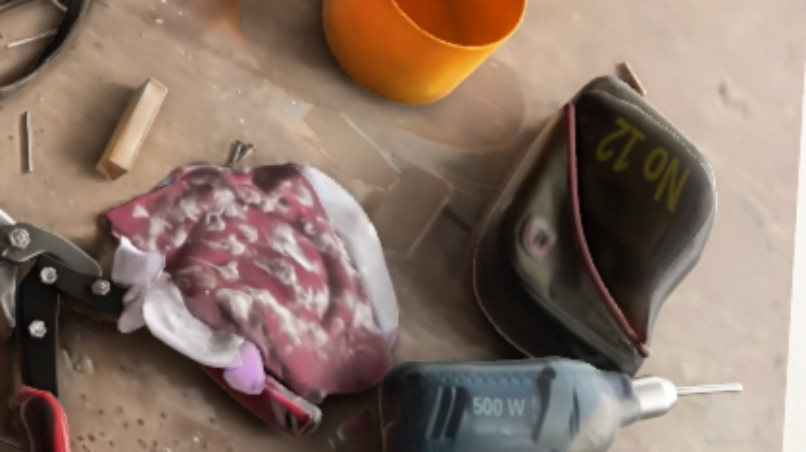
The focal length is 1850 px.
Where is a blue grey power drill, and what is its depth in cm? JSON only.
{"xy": [422, 412], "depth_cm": 108.7}
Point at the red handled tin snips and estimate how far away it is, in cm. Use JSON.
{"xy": [89, 293], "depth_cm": 105.8}
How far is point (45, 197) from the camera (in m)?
1.101
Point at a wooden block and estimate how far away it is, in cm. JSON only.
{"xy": [151, 97], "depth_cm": 114.3}
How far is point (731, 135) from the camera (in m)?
1.377
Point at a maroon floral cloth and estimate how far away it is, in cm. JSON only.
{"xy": [285, 272], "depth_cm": 111.7}
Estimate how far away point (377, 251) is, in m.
1.178
